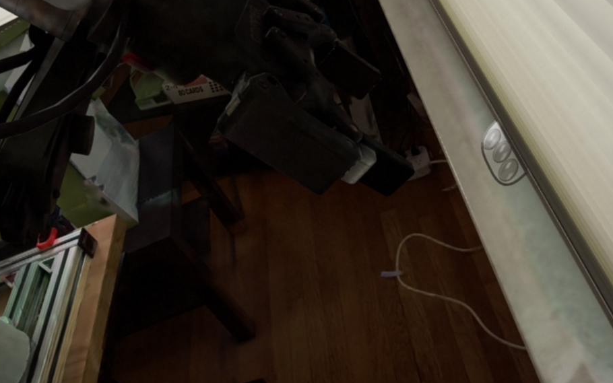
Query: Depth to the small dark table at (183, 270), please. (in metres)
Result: 1.44 m
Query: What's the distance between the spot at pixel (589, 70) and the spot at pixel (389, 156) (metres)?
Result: 0.14 m
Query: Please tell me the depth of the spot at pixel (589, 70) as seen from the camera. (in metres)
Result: 0.16 m
